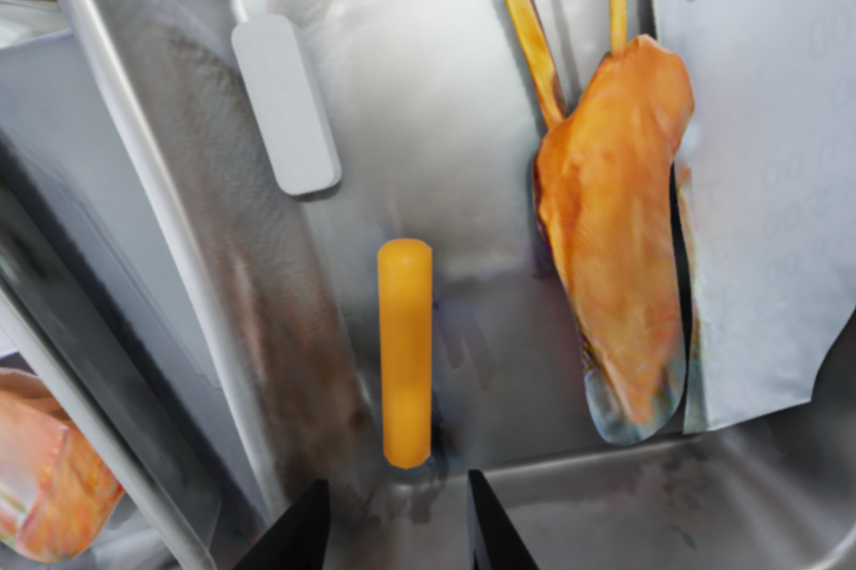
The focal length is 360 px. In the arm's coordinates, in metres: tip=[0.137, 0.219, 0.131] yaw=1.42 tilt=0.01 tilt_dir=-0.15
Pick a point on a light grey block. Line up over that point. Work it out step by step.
Light grey block: at (275, 89)
Spot straight below the gripper: (410, 375)
Error right in the image ≈ -0.044 m
Error up in the image ≈ 0.104 m
Image right, in the arm's axes = (cos(yaw), sin(yaw)) = (cos(1.42), sin(1.42)) = (0.150, 0.989)
Image up, in the arm's axes = (-sin(yaw), cos(yaw)) = (-0.989, 0.150)
Move = error right × image right + error up × image up = -0.044 × (0.150, 0.989) + 0.104 × (-0.989, 0.150) = (-0.109, -0.028) m
Target = tip + move = (0.137, 0.219) + (-0.109, -0.028) = (0.028, 0.191) m
Distance to move = √((-0.109)² + (-0.028)²) = 0.113 m
Already lined up (within 0.02 m)? 0.113 ≥ 0.02, so no
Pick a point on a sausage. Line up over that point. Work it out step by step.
Sausage: at (406, 261)
Spot straight below the gripper: (410, 375)
Error right in the image ≈ -0.001 m
Error up in the image ≈ 0.046 m
Image right, in the arm's axes = (cos(yaw), sin(yaw)) = (cos(1.42), sin(1.42)) = (0.150, 0.989)
Image up, in the arm's axes = (-sin(yaw), cos(yaw)) = (-0.989, 0.150)
Move = error right × image right + error up × image up = -0.001 × (0.150, 0.989) + 0.046 × (-0.989, 0.150) = (-0.046, 0.006) m
Target = tip + move = (0.137, 0.219) + (-0.046, 0.006) = (0.091, 0.225) m
Distance to move = √((-0.046)² + 0.006²) = 0.046 m
Already lined up (within 0.02 m)? 0.046 ≥ 0.02, so no
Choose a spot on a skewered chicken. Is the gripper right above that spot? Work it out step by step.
Skewered chicken: at (618, 237)
Spot straight below the gripper: (410, 375)
Error right in the image ≈ 0.073 m
Error up in the image ≈ 0.055 m
Image right, in the arm's axes = (cos(yaw), sin(yaw)) = (cos(1.42), sin(1.42)) = (0.150, 0.989)
Image up, in the arm's axes = (-sin(yaw), cos(yaw)) = (-0.989, 0.150)
Move = error right × image right + error up × image up = 0.073 × (0.150, 0.989) + 0.055 × (-0.989, 0.150) = (-0.043, 0.080) m
Target = tip + move = (0.137, 0.219) + (-0.043, 0.080) = (0.094, 0.299) m
Distance to move = √((-0.043)² + 0.080²) = 0.091 m
Lined up (within 0.02 m)? 0.091 ≥ 0.02, so no
